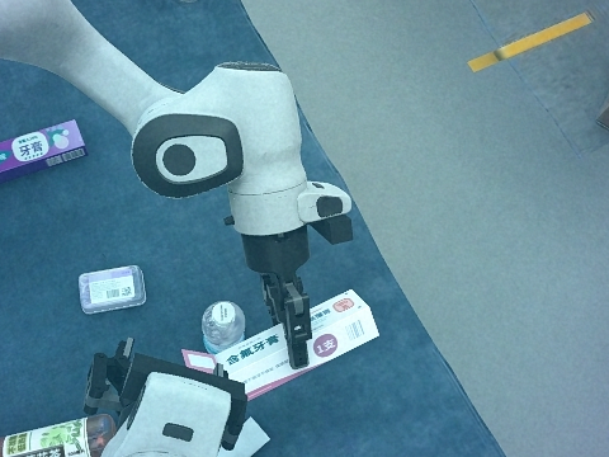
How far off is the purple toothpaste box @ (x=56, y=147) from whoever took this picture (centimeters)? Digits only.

110.0

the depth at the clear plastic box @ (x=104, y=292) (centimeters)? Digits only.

102.6

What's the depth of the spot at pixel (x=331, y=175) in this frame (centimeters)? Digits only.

117.6

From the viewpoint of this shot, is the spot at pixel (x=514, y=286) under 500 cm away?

Yep

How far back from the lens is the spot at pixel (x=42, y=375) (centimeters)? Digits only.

99.3

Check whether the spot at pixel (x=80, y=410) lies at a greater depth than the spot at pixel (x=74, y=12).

Yep

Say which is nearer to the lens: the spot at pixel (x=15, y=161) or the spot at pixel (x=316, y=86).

spot at pixel (x=15, y=161)

